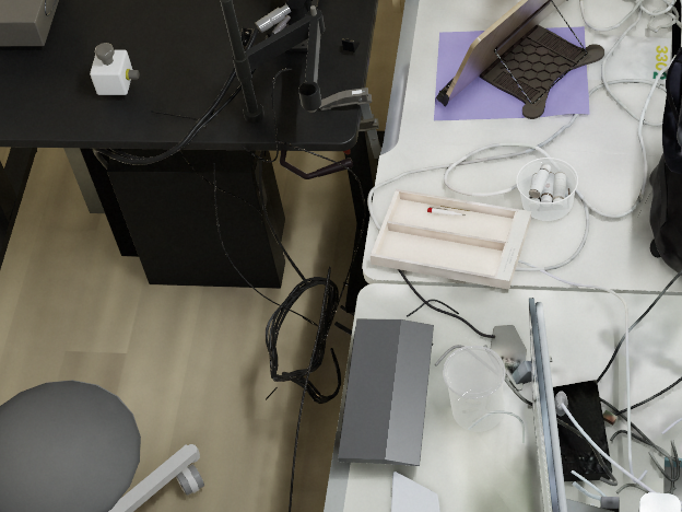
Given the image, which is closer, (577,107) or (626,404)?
(626,404)

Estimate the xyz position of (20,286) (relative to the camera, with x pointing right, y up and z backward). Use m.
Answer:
(-0.856, -0.080, -4.092)

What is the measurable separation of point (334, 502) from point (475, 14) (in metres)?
1.240

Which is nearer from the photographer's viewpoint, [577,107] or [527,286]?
[527,286]

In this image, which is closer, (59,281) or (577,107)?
(577,107)

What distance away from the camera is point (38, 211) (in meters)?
4.241

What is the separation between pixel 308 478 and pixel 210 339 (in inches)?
19.17

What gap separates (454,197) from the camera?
10.407ft

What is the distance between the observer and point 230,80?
3.338 m

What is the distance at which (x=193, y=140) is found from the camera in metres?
3.323

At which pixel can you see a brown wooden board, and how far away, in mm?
(536,64), 3356 mm

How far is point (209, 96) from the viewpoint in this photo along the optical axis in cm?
339.8

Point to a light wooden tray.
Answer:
(428, 243)

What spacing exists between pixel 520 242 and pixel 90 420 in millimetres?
969

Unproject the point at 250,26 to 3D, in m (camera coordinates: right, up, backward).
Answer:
(-0.205, 0.521, -3.517)

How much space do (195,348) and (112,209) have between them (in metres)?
0.416

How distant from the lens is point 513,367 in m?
2.905

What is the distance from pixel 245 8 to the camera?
3.557 metres

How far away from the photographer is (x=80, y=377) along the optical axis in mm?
3891

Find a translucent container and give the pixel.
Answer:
(479, 374)
